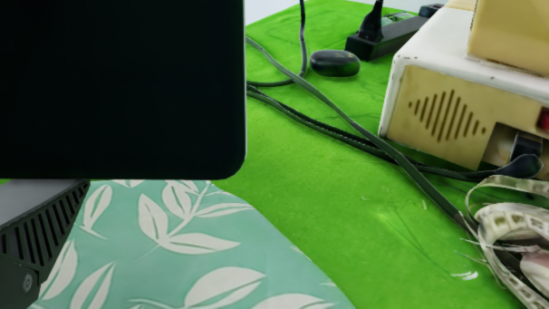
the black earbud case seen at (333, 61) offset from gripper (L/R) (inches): right 5.9
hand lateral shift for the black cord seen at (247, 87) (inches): right 2.3
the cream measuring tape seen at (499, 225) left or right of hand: right
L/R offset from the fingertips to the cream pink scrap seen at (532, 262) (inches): right 9.3
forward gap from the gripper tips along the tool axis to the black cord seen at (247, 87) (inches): 11.4
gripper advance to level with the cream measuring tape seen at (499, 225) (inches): 3.9
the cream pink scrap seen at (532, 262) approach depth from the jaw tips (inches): 3.3
